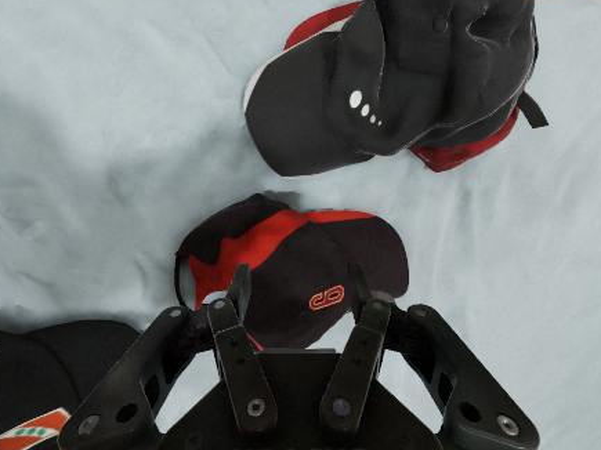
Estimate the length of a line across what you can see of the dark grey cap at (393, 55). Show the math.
True size ~ 23.0 cm
Edge pixels: (247, 86), (535, 26)
Size in the image = sqrt((535 - 247)**2 + (86 - 26)**2) = 294 px
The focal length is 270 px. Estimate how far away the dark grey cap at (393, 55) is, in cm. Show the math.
Depth = focal length * true size / size in the image = 270 * 23.0 / 294 = 21.1 cm
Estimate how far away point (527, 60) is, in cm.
20.5
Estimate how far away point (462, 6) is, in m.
0.175
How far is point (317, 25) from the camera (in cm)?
26.3
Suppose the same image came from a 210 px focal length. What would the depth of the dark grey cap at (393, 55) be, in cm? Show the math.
Depth = focal length * true size / size in the image = 210 * 23.0 / 294 = 16.4 cm
